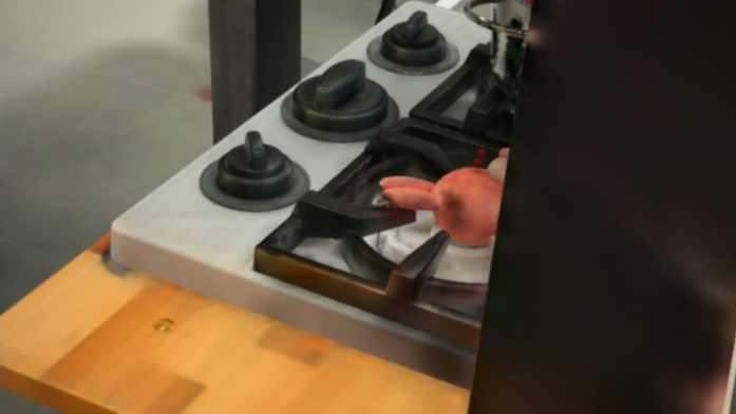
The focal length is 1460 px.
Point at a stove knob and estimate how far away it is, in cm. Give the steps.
Pixel: (355, 102)
Edge pixels: (323, 73), (355, 131)
Size in the image = sqrt((355 - 323)^2 + (131 - 73)^2) = 66 px
Real size: about 3.4 cm
Depth = focal length * real size / size in the image = 1460 * 3.4 / 66 = 75.2 cm
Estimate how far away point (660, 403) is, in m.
0.499
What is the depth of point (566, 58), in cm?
45.4
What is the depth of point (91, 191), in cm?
176.5
